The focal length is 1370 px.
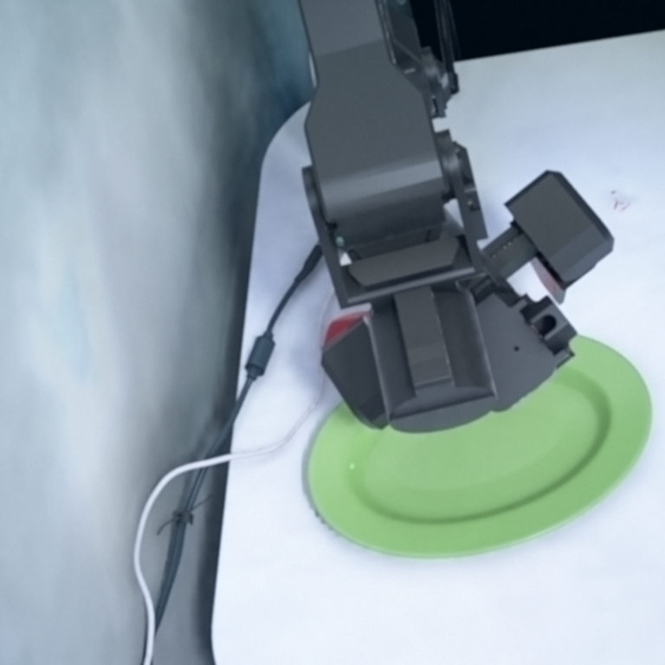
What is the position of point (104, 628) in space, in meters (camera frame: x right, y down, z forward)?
(-0.140, 0.182, 0.838)

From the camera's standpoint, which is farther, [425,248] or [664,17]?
[664,17]

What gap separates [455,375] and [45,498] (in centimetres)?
25.5

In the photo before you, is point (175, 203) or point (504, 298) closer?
point (504, 298)

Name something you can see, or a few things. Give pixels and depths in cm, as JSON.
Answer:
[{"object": "white cable", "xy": [144, 590], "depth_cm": 88.1}, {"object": "black cable", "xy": [265, 345], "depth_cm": 99.2}]

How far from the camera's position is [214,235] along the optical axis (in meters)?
1.14

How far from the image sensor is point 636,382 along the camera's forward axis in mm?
889

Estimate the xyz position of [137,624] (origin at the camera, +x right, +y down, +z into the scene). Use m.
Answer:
(-0.127, 0.191, 0.890)

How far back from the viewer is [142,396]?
0.94 meters

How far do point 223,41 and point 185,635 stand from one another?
0.54 metres

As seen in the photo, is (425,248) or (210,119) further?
(210,119)

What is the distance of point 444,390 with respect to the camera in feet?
2.22

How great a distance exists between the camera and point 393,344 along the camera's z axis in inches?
27.30

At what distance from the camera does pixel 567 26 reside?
126.4 centimetres

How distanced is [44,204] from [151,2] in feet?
0.95

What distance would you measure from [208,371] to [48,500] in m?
0.32

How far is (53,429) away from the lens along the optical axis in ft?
2.61

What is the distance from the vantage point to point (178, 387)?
3.327ft
